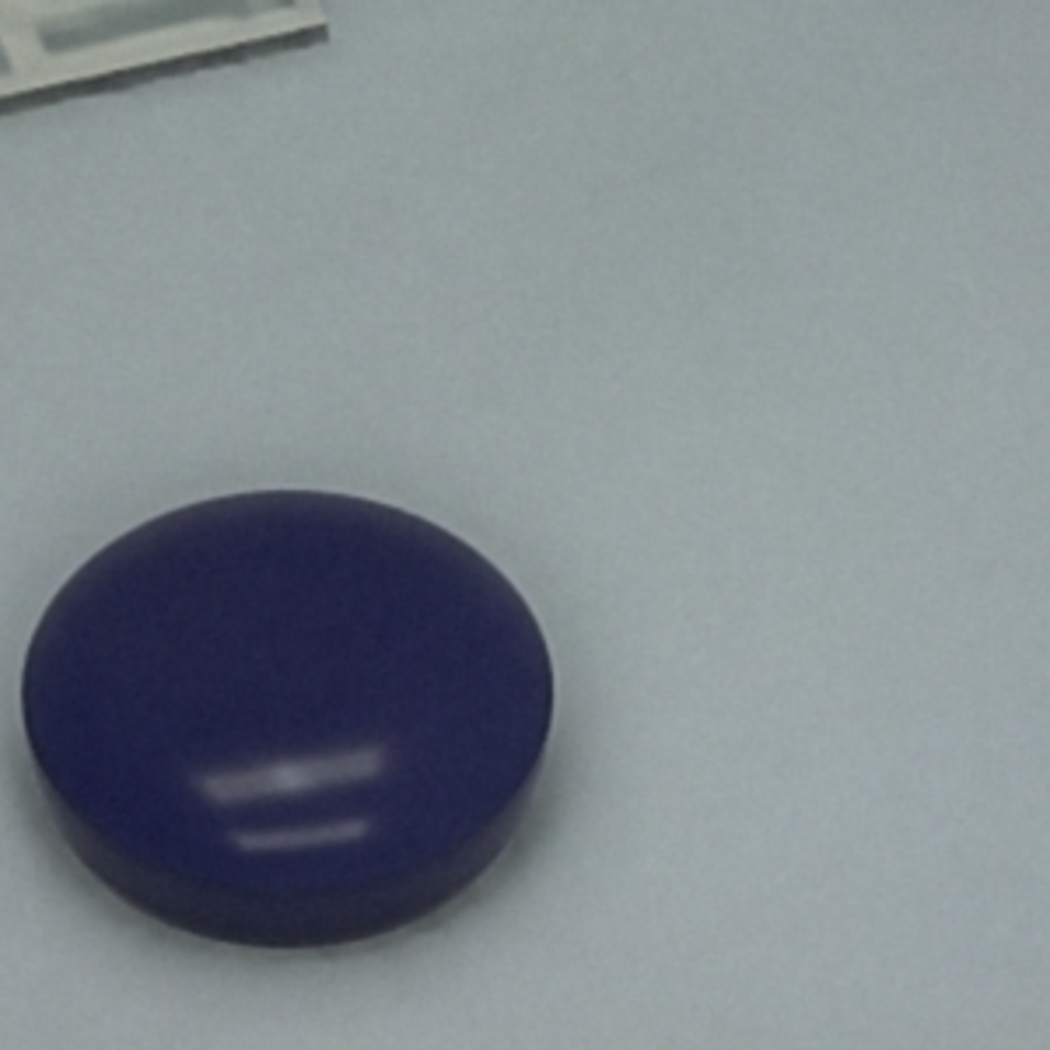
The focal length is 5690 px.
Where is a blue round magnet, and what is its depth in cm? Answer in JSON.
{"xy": [295, 705], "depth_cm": 31.4}
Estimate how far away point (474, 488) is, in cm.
34.0
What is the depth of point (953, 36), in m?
0.365
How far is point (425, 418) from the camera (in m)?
0.344
